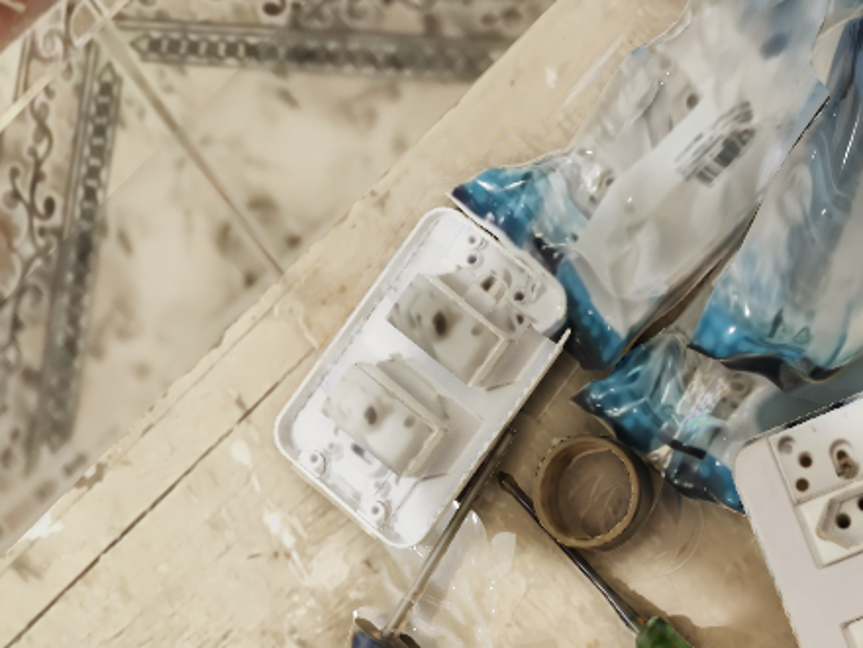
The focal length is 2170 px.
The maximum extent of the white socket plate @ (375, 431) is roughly 12 cm.
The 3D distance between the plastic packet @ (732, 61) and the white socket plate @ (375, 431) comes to 20 cm.
